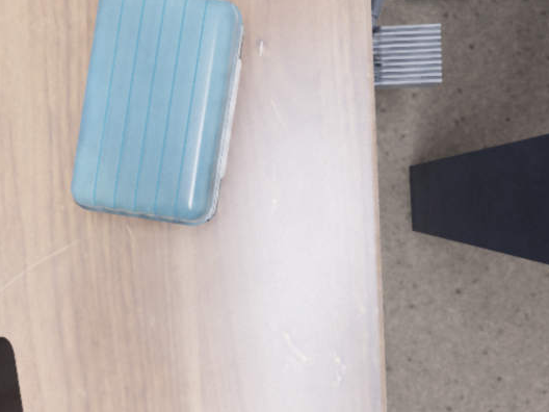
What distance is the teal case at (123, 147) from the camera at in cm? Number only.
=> 27.5
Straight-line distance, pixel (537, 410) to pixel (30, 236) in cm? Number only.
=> 120.9
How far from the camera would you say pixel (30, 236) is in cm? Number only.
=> 32.5
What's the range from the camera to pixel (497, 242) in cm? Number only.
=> 72.3
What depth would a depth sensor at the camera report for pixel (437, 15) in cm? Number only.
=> 118.3
